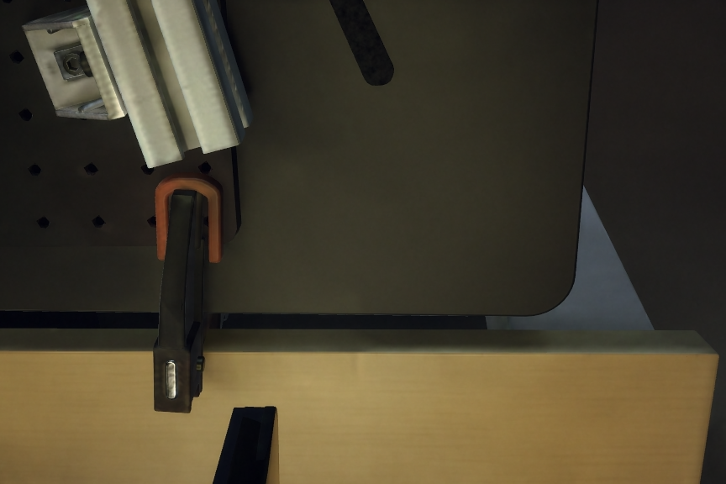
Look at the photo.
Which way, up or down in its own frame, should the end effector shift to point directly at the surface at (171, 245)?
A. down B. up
A

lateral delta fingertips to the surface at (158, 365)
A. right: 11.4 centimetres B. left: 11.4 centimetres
B

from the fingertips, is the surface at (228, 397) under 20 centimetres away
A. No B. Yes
A

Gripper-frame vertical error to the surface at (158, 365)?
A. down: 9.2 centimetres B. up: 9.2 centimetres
A

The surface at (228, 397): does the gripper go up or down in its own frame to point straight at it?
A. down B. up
A

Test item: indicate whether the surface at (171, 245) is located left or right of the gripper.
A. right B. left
B

